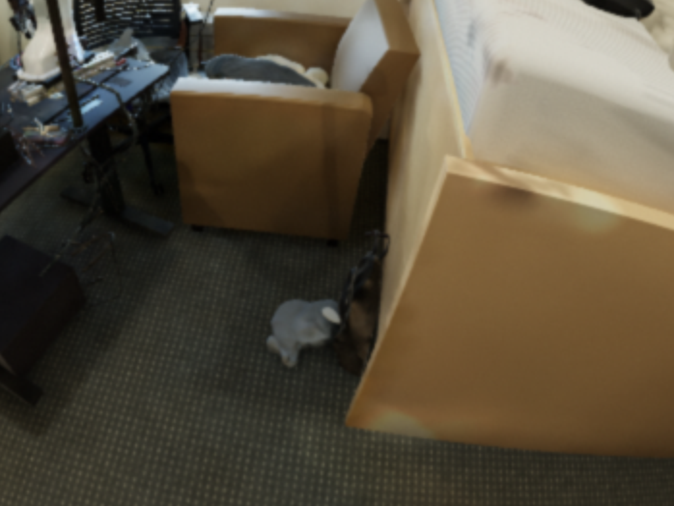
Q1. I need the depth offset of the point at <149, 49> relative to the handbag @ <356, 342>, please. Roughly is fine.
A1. 0.6 meters.

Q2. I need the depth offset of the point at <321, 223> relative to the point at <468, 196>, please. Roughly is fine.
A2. 1.0 meters.

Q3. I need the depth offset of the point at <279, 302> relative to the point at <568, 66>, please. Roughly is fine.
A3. 1.0 meters.

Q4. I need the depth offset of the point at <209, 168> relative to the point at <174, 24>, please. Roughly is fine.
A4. -0.3 meters.

